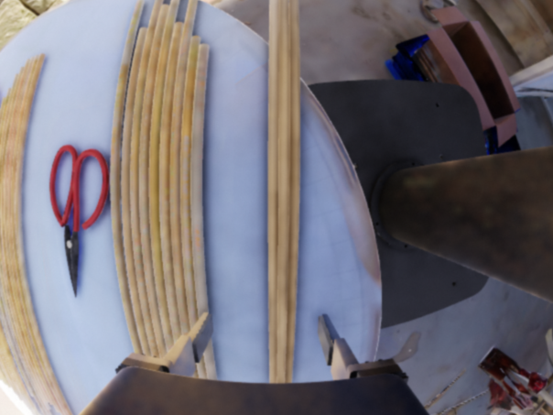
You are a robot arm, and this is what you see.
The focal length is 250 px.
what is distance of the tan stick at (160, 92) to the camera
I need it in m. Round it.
About 0.19 m
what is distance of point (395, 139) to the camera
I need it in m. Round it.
About 0.50 m
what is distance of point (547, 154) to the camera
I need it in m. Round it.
About 0.13 m
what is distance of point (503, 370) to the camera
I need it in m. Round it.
About 0.83 m
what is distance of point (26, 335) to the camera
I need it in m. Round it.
About 0.21 m
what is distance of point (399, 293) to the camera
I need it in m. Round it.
About 0.52 m
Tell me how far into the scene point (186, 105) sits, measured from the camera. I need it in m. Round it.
About 0.19 m
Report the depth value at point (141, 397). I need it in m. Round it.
About 0.08 m
